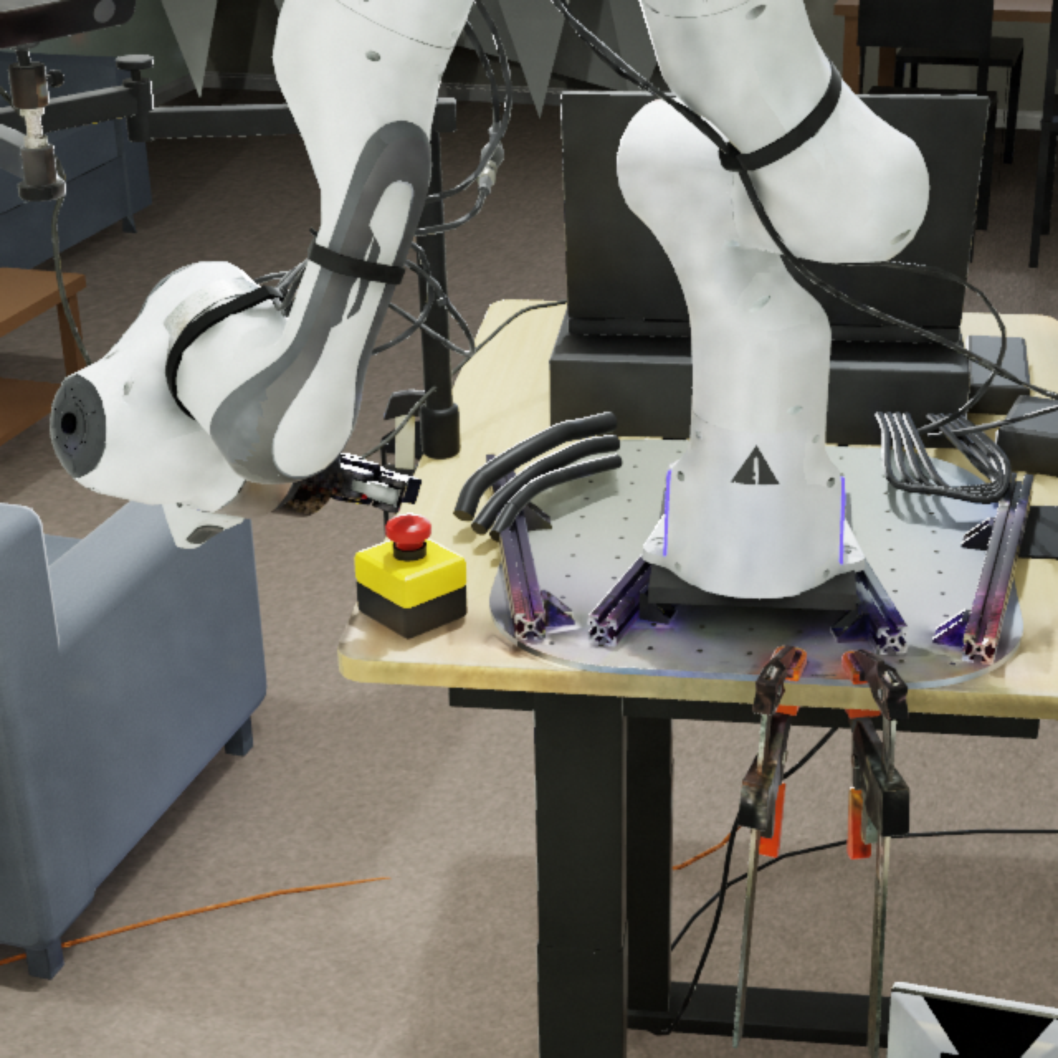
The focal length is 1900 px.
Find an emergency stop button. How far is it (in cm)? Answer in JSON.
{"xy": [402, 602], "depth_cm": 156.6}
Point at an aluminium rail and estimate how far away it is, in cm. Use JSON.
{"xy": [986, 610], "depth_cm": 156.7}
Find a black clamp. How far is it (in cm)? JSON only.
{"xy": [876, 794], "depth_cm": 147.0}
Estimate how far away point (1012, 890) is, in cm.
303.3
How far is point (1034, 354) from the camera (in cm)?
216.4
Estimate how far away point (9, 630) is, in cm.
259.9
